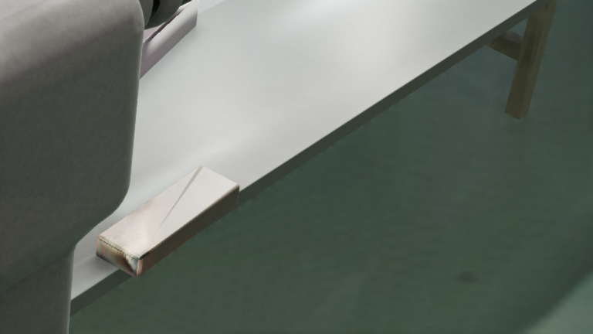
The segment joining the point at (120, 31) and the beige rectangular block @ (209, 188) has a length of 70 cm.
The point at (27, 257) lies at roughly 120 cm from the camera.
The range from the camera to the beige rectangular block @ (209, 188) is 186 cm.
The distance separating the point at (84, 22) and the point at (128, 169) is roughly 16 cm.
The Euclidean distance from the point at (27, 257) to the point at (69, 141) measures 10 cm.
